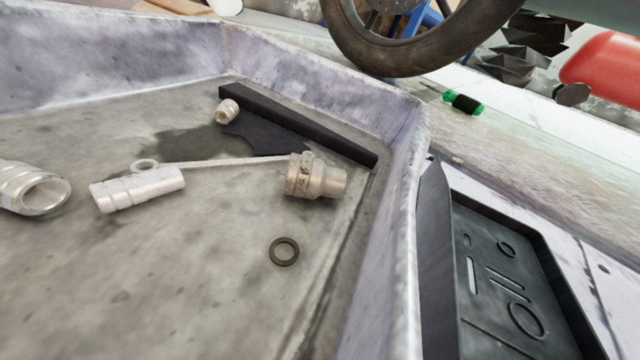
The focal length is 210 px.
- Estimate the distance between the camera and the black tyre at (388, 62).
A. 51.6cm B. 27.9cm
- A.
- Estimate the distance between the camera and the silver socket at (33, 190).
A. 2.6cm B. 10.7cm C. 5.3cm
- B.
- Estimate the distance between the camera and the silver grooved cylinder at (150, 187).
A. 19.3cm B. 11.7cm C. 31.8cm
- B.
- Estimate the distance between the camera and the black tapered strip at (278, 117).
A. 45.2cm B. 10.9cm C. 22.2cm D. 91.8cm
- C.
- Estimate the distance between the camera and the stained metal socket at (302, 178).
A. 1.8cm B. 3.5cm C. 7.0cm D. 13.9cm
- D.
